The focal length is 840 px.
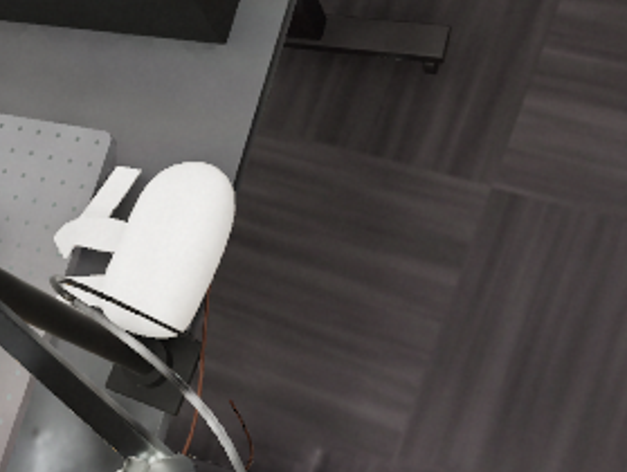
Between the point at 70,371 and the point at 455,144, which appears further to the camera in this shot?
the point at 455,144

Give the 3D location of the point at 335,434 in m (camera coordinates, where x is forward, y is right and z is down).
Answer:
(1.517, 0.042, 0.367)

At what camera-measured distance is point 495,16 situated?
170.7 cm

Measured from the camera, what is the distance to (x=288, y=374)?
158.1 centimetres

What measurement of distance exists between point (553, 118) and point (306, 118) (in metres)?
0.488

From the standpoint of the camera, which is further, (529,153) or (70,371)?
(529,153)

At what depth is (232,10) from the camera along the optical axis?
0.920m

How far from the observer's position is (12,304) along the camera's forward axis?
59.5 centimetres

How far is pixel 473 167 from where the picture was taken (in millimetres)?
1616

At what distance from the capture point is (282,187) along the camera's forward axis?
1.714 metres

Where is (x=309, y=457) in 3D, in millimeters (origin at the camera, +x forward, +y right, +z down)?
(1517, -8, 410)

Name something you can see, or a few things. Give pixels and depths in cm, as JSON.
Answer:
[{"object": "white rounded capsule", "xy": [189, 214], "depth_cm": 77.9}]

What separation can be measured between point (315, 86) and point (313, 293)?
441 mm

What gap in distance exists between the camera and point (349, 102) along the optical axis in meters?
1.735

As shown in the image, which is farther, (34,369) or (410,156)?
(410,156)

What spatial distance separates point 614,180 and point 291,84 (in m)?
0.678

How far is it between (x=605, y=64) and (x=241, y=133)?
38.76 inches

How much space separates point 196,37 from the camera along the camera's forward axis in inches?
36.22
